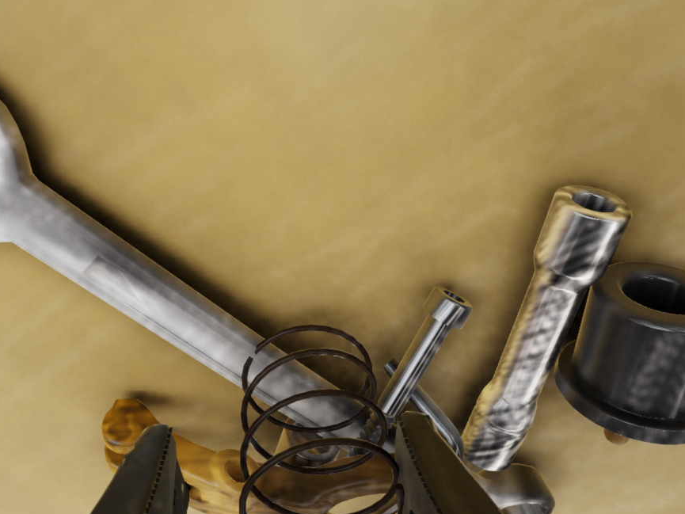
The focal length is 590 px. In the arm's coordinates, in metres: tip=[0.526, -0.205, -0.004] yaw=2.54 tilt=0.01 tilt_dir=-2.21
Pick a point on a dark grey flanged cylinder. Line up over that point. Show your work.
Dark grey flanged cylinder: pixel (626, 386)
Going straight down, the gripper lands at: (279, 324)
Offset right in the picture ≈ 0.062 m
Offset up in the picture ≈ 0.000 m
Picture right, in the arm's axes = (cos(yaw), sin(yaw)) = (cos(2.54), sin(2.54)) = (-0.824, 0.566)
Picture up, in the arm's axes = (-sin(yaw), cos(yaw)) = (-0.566, -0.824)
Move = offset right × picture right + offset up × picture up = 0.062 × (-0.824, 0.566) + 0.000 × (-0.566, -0.824) = (-0.051, 0.035) m
New position = tip + move = (0.526, -0.205) + (-0.051, 0.035) = (0.475, -0.170) m
Length of the move = √((-0.051)² + 0.035²) = 0.062 m
Lined up already (within 0.02 m)? 0.062 ≥ 0.02, so no
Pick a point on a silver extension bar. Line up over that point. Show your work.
Silver extension bar: pixel (542, 317)
Going straight down, the gripper lands at: (279, 324)
Offset right in the picture ≈ 0.050 m
Offset up in the picture ≈ 0.007 m
Picture right, in the arm's axes = (cos(yaw), sin(yaw)) = (cos(2.54), sin(2.54)) = (-0.824, 0.566)
Picture up, in the arm's axes = (-sin(yaw), cos(yaw)) = (-0.566, -0.824)
Move = offset right × picture right + offset up × picture up = 0.050 × (-0.824, 0.566) + 0.007 × (-0.566, -0.824) = (-0.045, 0.023) m
New position = tip + move = (0.526, -0.205) + (-0.045, 0.023) = (0.481, -0.182) m
Length of the move = √((-0.045)² + 0.023²) = 0.051 m
Lined up already (within 0.02 m)? 0.051 ≥ 0.02, so no
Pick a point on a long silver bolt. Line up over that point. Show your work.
Long silver bolt: pixel (431, 332)
Going straight down, the gripper lands at: (279, 324)
Offset right in the picture ≈ 0.029 m
Offset up in the picture ≈ 0.003 m
Picture right, in the arm's axes = (cos(yaw), sin(yaw)) = (cos(2.54), sin(2.54)) = (-0.824, 0.566)
Picture up, in the arm's axes = (-sin(yaw), cos(yaw)) = (-0.566, -0.824)
Move = offset right × picture right + offset up × picture up = 0.029 × (-0.824, 0.566) + 0.003 × (-0.566, -0.824) = (-0.026, 0.014) m
New position = tip + move = (0.526, -0.205) + (-0.026, 0.014) = (0.500, -0.191) m
Length of the move = √((-0.026)² + 0.014²) = 0.030 m
Lined up already (within 0.02 m)? 0.030 ≥ 0.02, so no
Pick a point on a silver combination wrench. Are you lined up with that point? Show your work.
Silver combination wrench: pixel (78, 248)
Going straight down, the gripper lands at: (279, 324)
Offset right in the picture ≈ -0.034 m
Offset up in the picture ≈ 0.027 m
Picture right, in the arm's axes = (cos(yaw), sin(yaw)) = (cos(2.54), sin(2.54)) = (-0.824, 0.566)
Picture up, in the arm's axes = (-sin(yaw), cos(yaw)) = (-0.566, -0.824)
Move = offset right × picture right + offset up × picture up = -0.034 × (-0.824, 0.566) + 0.027 × (-0.566, -0.824) = (0.013, -0.041) m
New position = tip + move = (0.526, -0.205) + (0.013, -0.041) = (0.539, -0.246) m
Length of the move = √(0.013² + (-0.041)²) = 0.043 m
Lined up (within 0.02 m)? 0.043 ≥ 0.02, so no
